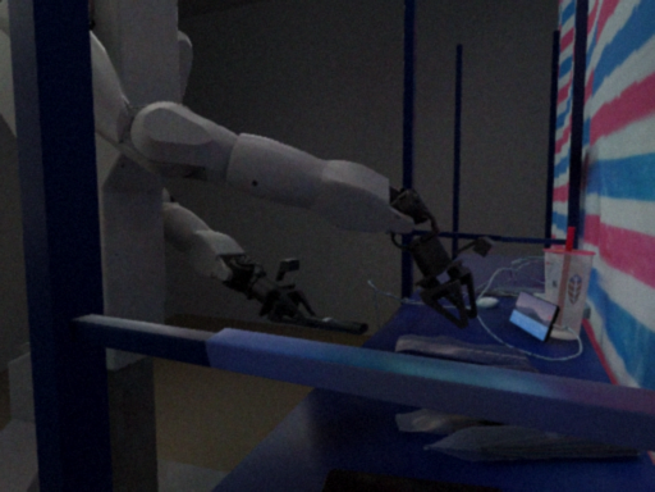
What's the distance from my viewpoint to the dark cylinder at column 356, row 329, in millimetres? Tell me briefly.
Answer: Estimated at 894 millimeters.
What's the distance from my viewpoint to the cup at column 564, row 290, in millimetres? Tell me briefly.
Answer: Estimated at 853 millimeters.
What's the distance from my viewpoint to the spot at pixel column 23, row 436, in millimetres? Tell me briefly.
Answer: Estimated at 1078 millimeters.
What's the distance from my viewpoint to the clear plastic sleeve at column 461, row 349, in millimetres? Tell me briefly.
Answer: Estimated at 758 millimeters.
